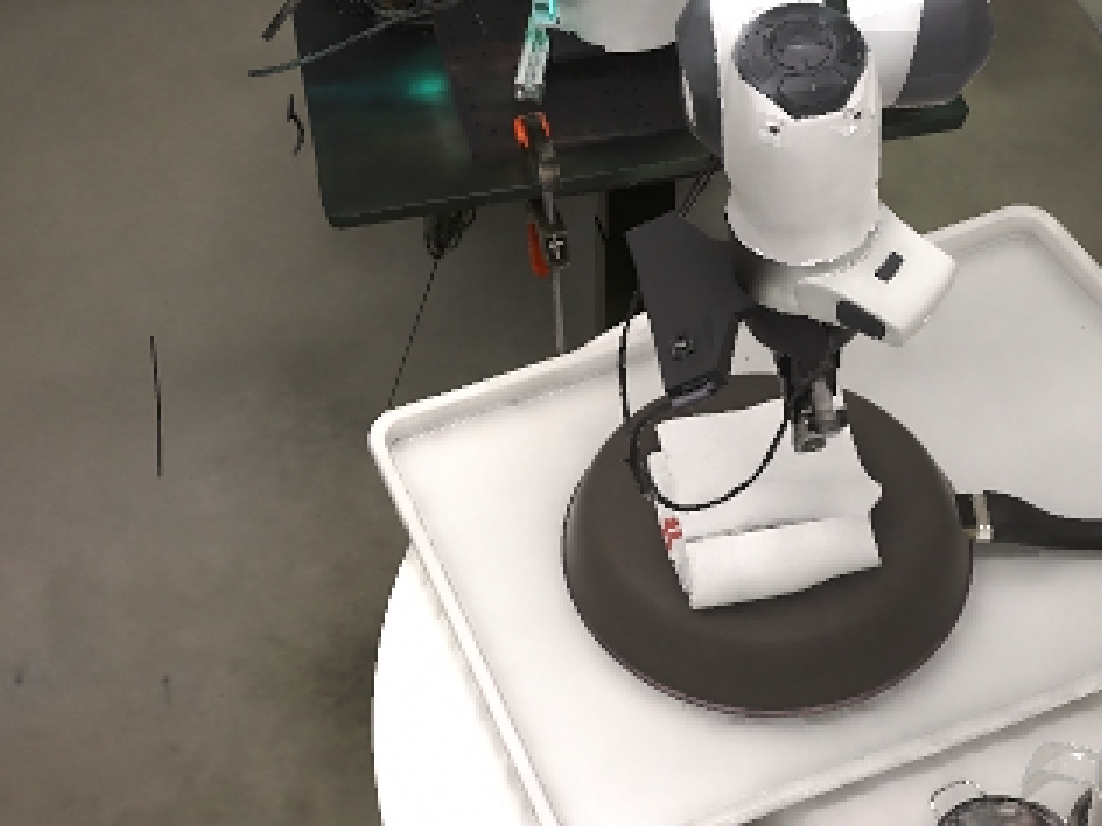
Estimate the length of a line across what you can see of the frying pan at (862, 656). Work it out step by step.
Actual span: about 21.6 cm
Edges: (870, 399), (913, 671)
Span in the image = sqrt((913 - 870)^2 + (671 - 399)^2) = 275 px
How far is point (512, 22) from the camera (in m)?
1.72
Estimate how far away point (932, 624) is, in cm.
123.7
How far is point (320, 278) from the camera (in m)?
2.67
